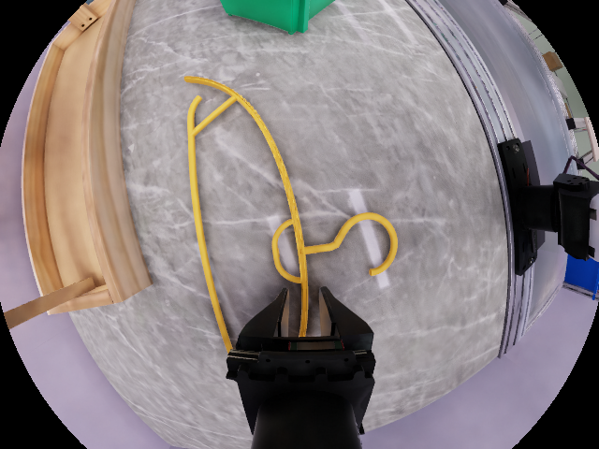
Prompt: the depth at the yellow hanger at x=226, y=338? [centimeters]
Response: Roughly 18.6 cm.

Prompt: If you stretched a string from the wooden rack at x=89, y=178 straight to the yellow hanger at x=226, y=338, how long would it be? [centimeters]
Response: Roughly 20.7 cm.

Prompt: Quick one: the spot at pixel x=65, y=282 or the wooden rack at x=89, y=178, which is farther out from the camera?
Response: The spot at pixel x=65, y=282.

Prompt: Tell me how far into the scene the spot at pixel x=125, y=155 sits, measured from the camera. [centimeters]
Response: Roughly 17.7 cm.

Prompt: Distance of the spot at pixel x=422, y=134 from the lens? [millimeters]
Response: Roughly 184 mm.

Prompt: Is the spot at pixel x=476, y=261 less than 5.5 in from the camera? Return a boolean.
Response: False

